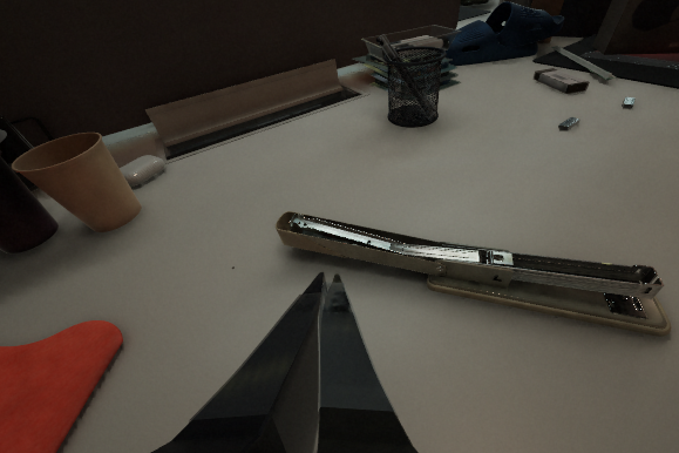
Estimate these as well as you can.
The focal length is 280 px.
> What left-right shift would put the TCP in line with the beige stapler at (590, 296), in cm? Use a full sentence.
Centering the tool tip on the beige stapler at (590, 296) calls for a sideways translation of 17.9 cm right.
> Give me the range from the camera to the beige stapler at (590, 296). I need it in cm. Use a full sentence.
From the look of it, the beige stapler at (590, 296) is 20.6 cm from the camera.
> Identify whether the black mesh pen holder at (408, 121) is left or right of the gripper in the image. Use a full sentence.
With respect to the fingers, the black mesh pen holder at (408, 121) is located on the right.
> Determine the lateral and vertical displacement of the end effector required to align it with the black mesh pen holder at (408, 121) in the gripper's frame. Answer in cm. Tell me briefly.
The gripper should go 8.1 cm right and 2.4 cm down.
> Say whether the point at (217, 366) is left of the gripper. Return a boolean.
True
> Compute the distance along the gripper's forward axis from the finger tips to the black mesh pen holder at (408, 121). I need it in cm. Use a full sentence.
The approach-axis offset between the TCP and the black mesh pen holder at (408, 121) is 37.4 cm.
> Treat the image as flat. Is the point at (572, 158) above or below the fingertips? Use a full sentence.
The point at (572, 158) appears above the fingertips in the image.
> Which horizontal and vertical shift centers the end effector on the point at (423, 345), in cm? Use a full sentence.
Lining up the fingers on the point at (423, 345) means moving them 5.6 cm right and 10.9 cm down.
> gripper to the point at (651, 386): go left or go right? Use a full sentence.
From the hand's current position, the point at (651, 386) is to the right.
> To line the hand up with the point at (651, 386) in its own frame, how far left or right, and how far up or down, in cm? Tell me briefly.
Shift 18.8 cm right and 10.3 cm down.
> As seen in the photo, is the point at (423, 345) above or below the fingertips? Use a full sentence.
The point at (423, 345) appears below the fingertips in the photo.
